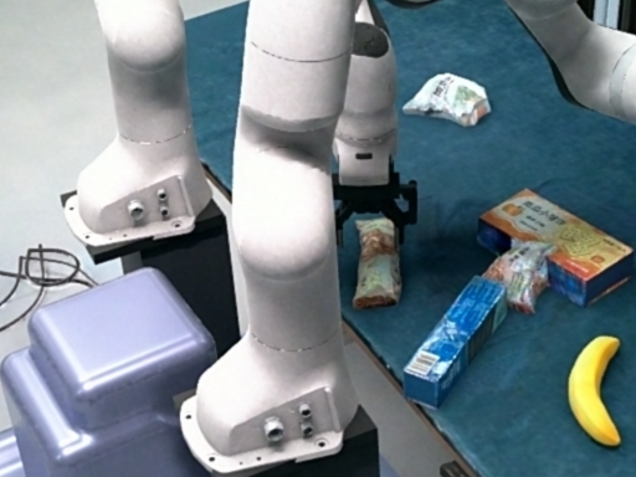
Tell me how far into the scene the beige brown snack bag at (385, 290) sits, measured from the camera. around 188 cm
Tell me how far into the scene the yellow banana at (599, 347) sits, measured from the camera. around 175 cm
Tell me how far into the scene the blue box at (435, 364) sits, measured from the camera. around 171 cm
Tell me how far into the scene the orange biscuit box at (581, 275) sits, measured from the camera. around 184 cm
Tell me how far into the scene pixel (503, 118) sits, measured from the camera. around 223 cm
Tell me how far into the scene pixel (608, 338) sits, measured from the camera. around 177 cm
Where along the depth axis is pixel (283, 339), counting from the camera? around 159 cm
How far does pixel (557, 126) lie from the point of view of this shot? around 221 cm
